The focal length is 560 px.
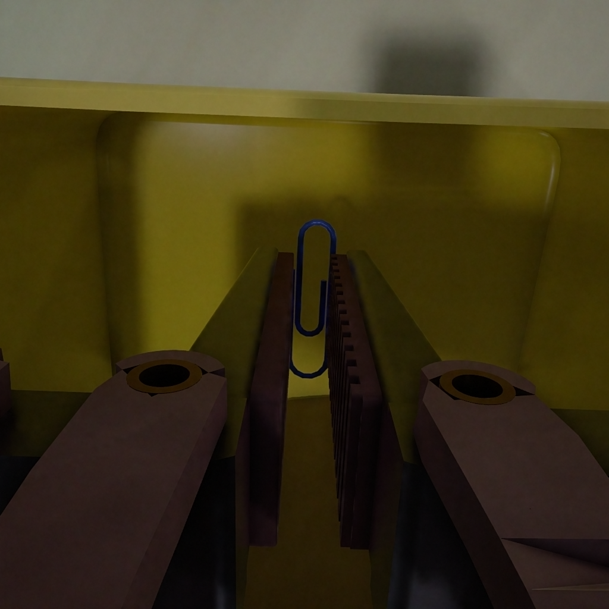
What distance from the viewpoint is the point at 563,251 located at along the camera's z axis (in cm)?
14.0

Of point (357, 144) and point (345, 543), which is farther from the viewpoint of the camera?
point (357, 144)

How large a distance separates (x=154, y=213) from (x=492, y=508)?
13.2cm

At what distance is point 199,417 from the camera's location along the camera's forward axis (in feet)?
0.129

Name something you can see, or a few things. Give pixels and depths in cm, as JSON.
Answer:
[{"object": "blue paper clip", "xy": [322, 315], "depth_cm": 11.2}]

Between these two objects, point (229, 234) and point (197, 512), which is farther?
point (229, 234)

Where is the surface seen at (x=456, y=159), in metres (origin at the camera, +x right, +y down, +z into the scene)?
(0.039, -0.038, 0.144)

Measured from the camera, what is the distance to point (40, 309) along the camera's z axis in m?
0.117

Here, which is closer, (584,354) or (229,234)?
(584,354)

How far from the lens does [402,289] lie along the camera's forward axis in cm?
15.6

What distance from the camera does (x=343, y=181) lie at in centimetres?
14.6

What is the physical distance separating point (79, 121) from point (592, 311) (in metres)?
0.123

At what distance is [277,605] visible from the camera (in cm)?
9.8

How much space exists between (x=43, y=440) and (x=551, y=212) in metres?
0.139

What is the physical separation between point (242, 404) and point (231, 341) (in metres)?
0.015

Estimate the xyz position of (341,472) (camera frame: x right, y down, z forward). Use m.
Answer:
(0.004, 0.020, 0.065)

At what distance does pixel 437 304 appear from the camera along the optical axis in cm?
15.8

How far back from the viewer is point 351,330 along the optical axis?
7.1cm
